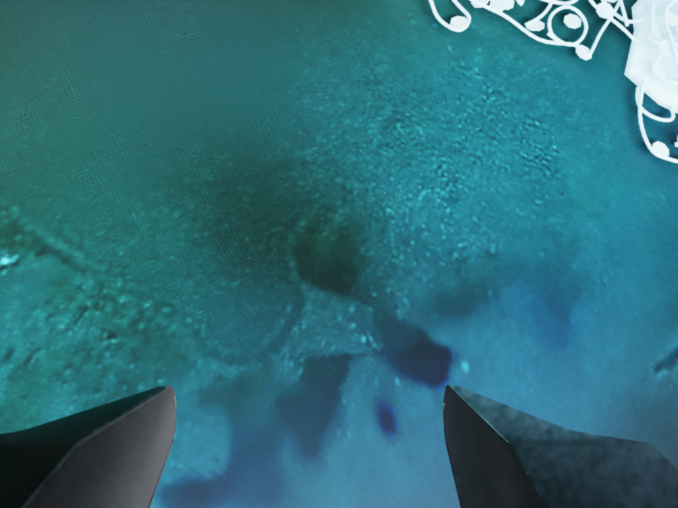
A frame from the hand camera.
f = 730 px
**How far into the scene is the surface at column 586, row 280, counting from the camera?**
37.0 cm

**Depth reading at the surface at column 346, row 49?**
38.2 cm

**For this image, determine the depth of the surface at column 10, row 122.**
32.0 cm

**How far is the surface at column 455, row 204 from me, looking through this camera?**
36.5 cm

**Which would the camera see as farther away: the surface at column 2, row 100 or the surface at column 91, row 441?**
the surface at column 2, row 100

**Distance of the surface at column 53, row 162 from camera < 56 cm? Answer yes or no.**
yes

